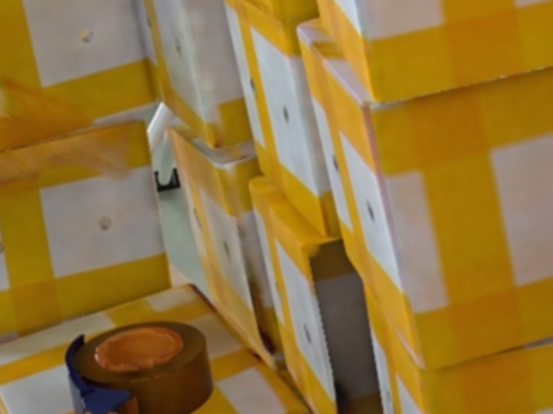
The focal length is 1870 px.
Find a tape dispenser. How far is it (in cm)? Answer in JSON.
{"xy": [142, 390], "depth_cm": 151.6}
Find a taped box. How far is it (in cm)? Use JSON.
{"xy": [10, 69], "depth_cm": 171.5}
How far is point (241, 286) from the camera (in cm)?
163.8
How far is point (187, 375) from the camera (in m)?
1.530
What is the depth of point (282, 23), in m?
1.334
